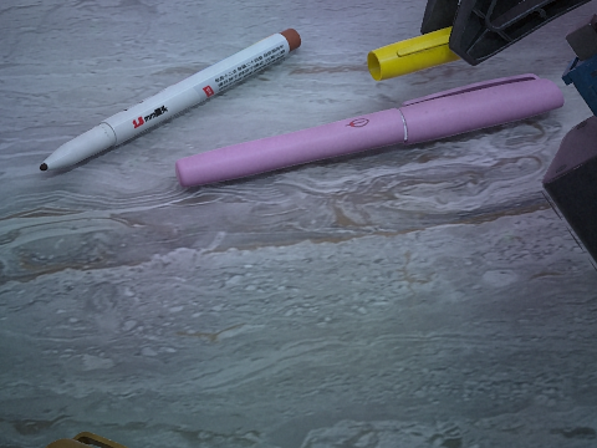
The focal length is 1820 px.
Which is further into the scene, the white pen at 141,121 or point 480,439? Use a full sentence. Seen from the camera, of the white pen at 141,121 and point 480,439 the further one is the white pen at 141,121.
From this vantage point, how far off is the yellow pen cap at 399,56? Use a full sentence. The yellow pen cap at 399,56 sits 62.5 centimeters from the camera.
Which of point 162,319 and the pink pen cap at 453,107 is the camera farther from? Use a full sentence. Of point 162,319 and the pink pen cap at 453,107, the one with the larger depth is the pink pen cap at 453,107.
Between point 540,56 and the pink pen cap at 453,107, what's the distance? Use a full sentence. From point 540,56 to the pink pen cap at 453,107 it is 7.8 centimeters.
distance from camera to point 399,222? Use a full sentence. Relative to the camera, point 399,222 sits at a depth of 58.8 centimeters.
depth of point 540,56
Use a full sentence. In camera coordinates, point 540,56 has a depth of 69.3 centimeters.
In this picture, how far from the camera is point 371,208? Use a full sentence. The camera sees point 371,208 at a depth of 59.8 centimeters.
